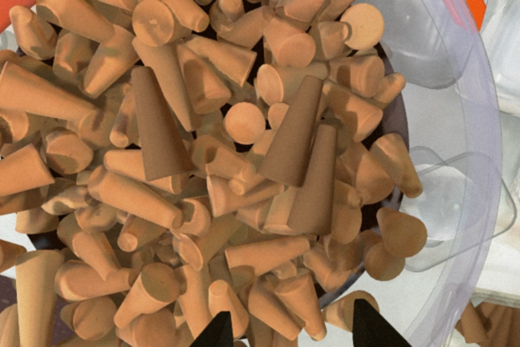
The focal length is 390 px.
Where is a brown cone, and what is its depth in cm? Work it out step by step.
Pixel: (167, 147)
Endpoints: (143, 66), (170, 175)
Span in the image = sqrt((170 - 143)^2 + (175 - 66)^2) = 112 px
Real span ≈ 4.0 cm
Depth = focal length * real span / span in the image = 390 * 4.0 / 112 = 13.9 cm
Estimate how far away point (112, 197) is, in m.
0.150
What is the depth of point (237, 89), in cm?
17.6
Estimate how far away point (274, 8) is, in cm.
17.1
